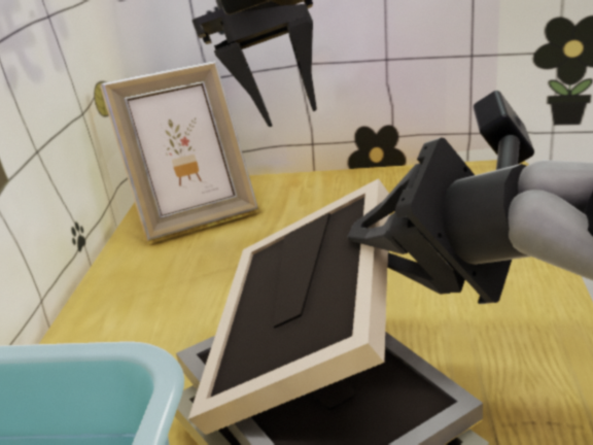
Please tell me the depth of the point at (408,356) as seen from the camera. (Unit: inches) Maybe 20.4 inches.
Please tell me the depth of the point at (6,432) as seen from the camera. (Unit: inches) Maybe 15.5 inches.
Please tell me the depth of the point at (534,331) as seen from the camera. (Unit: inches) Maybe 24.3 inches.
